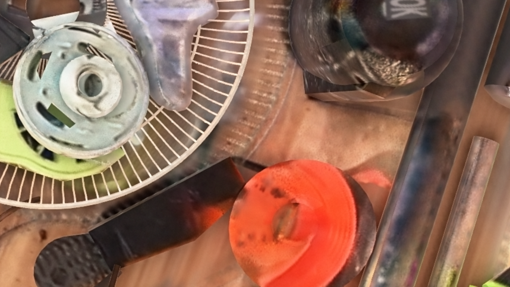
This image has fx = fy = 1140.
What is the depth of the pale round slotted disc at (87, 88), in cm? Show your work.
Physical size ≈ 11.5 cm
Opposite edges: (16, 66), (147, 107)
Apparent size = √((147 − 16)² + (107 − 66)²) = 137 px
Depth = focal length × physical size ÷ apparent size = 1140 × 11.5 ÷ 137 = 95.7 cm
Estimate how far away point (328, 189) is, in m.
0.96
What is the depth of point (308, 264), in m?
0.96
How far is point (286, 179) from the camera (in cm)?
95.8
